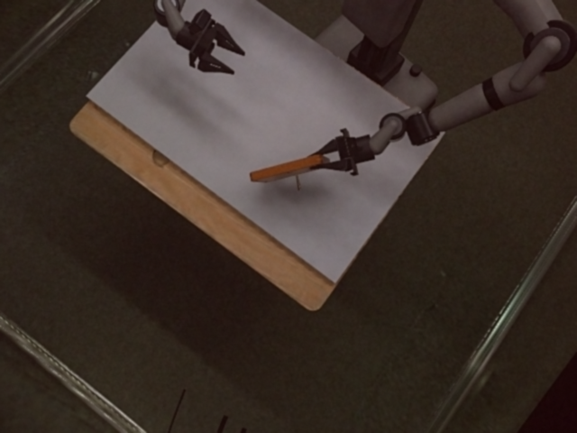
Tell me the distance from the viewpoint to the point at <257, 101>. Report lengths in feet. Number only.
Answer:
4.4
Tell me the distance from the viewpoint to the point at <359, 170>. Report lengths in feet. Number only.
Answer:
4.3
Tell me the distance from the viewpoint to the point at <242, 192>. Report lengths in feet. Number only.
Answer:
4.2
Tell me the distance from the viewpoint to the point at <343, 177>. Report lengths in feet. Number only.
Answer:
4.3
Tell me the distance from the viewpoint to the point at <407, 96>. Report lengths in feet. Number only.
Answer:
6.0
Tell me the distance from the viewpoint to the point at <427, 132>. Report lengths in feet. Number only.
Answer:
3.5
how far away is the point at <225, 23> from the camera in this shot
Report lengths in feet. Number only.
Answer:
4.6
